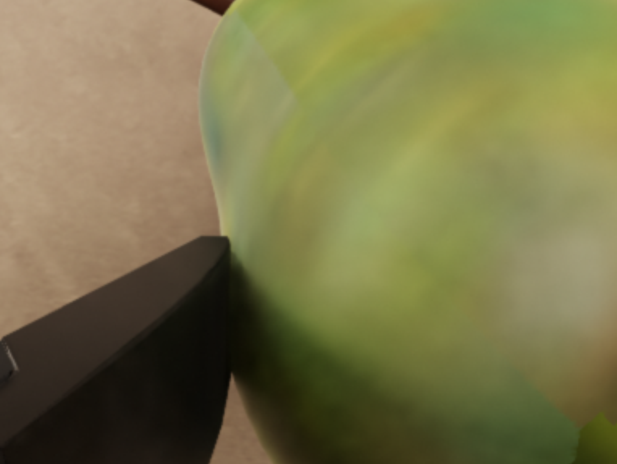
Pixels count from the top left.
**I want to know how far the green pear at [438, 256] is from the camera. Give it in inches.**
approximately 3.3in

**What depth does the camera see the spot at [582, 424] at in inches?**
approximately 3.3in

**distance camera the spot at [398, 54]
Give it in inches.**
approximately 3.8in

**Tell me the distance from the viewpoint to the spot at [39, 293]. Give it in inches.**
approximately 9.7in

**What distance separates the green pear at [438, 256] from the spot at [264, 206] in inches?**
approximately 0.9in

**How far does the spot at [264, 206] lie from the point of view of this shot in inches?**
approximately 3.9in

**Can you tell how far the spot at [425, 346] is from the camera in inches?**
approximately 3.3in

